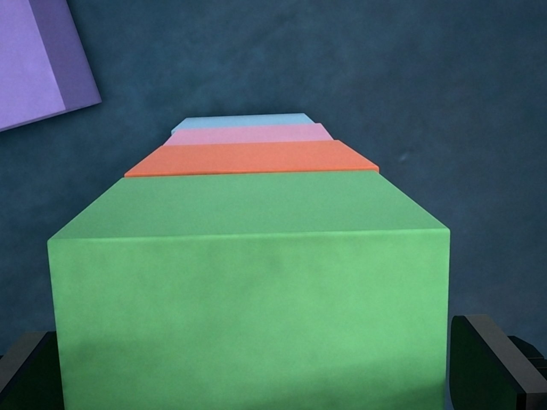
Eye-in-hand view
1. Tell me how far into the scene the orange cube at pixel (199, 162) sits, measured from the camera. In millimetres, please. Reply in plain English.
Its depth is about 200 millimetres.
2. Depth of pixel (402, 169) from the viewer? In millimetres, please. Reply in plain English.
Roughly 392 millimetres.
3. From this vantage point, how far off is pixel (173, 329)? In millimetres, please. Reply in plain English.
I'd say 119 millimetres.
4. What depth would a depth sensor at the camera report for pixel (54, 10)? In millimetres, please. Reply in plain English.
337 millimetres.
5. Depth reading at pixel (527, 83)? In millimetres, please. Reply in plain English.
About 383 millimetres.
